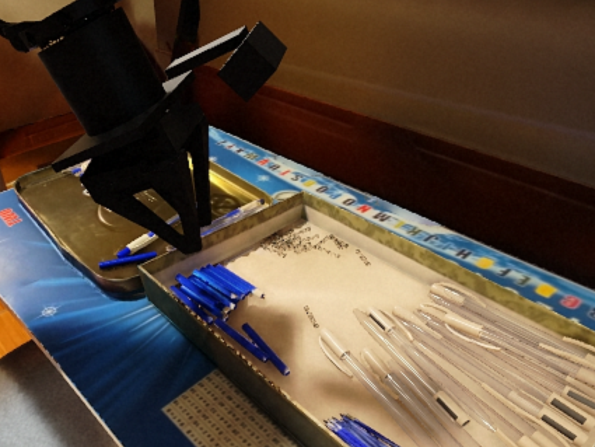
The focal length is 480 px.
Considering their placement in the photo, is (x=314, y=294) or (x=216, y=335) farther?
(x=314, y=294)

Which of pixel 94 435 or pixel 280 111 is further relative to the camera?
pixel 280 111

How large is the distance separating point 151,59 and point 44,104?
357 millimetres

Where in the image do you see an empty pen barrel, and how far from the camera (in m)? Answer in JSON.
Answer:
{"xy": [522, 428], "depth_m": 0.331}

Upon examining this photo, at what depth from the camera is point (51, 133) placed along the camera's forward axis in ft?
4.08

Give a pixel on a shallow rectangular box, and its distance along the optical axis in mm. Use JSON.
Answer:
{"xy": [333, 292], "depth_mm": 437}

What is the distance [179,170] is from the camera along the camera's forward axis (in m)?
0.28

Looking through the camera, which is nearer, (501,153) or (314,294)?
(314,294)

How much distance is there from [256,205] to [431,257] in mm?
193

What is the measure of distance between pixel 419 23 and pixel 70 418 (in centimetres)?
82.9

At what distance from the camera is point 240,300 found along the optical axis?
41.6 cm

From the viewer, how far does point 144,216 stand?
0.31 m

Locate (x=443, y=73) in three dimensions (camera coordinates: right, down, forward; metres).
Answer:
(0.240, -0.254, 0.909)

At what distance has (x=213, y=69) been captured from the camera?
50.24 inches

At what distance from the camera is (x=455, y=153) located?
933mm

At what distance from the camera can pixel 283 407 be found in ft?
1.01

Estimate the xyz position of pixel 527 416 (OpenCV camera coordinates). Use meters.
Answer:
(0.149, 0.131, 0.340)

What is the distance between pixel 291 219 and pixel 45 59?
30.8 centimetres

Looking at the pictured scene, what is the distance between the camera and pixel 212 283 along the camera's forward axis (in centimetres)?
41.5
